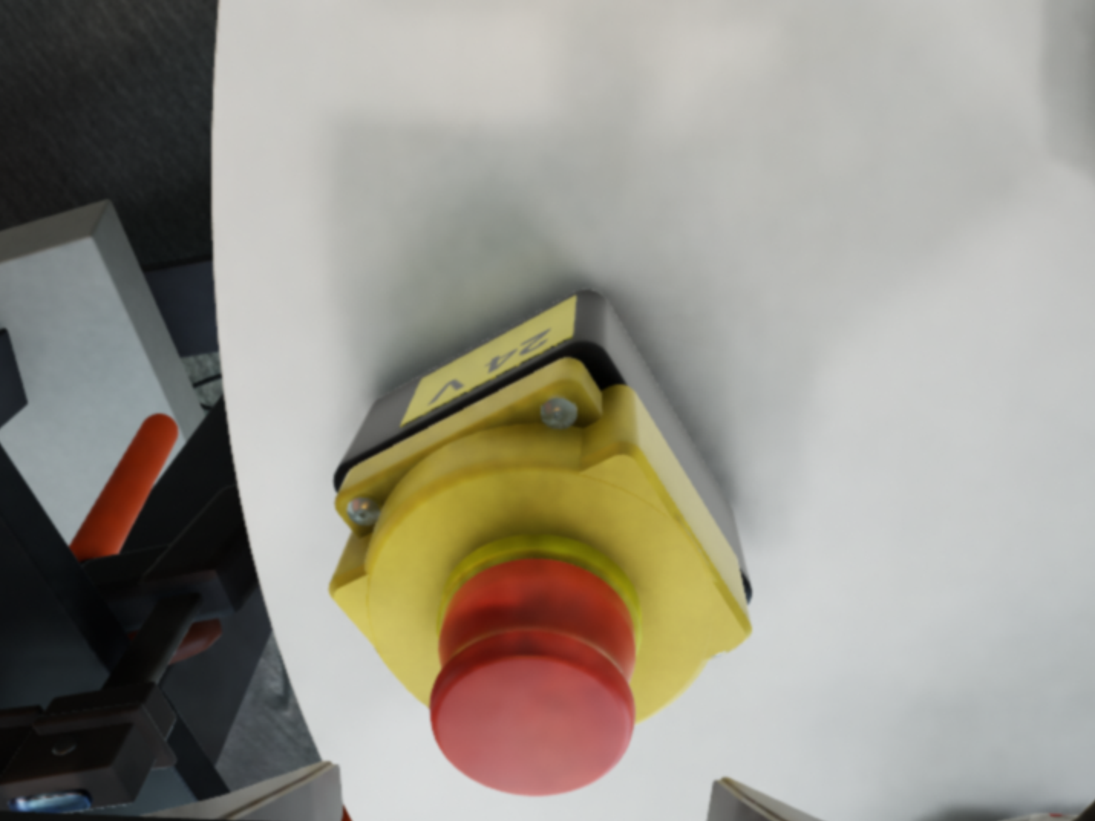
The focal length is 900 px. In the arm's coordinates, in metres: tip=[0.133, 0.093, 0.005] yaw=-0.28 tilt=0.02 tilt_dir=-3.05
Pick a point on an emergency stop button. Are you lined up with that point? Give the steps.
Emergency stop button: at (484, 564)
Going straight down, the gripper lands at: (530, 735)
Error right in the image: about -0.011 m
Error up in the image: about 0.016 m
Image right, in the arm's axes = (cos(yaw), sin(yaw)) = (cos(-0.28), sin(-0.28)) = (0.961, -0.276)
Image up, in the arm's axes = (-sin(yaw), cos(yaw)) = (0.276, 0.961)
Move = error right * image right + error up * image up = -0.011 * (0.961, -0.276) + 0.016 * (0.276, 0.961) = (-0.006, 0.018) m
Target = tip + move = (0.133, 0.093) + (-0.006, 0.018) = (0.127, 0.111) m
Distance to move = sqrt((-0.006)^2 + 0.018^2) = 0.019 m
Lined up (within 0.02 m)? 0.019 < 0.02, so yes
